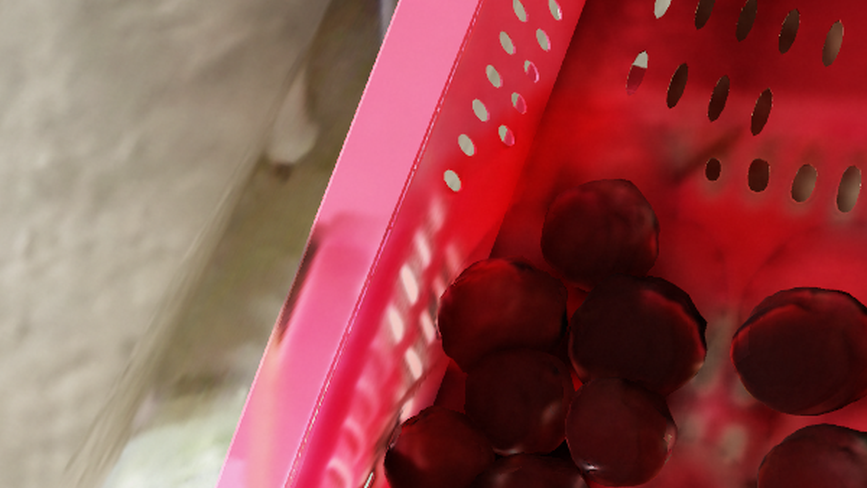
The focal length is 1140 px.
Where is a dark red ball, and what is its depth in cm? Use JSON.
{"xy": [538, 404], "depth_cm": 46.6}
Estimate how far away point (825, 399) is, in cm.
45.4
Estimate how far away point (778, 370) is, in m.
0.454
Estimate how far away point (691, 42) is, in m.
0.566
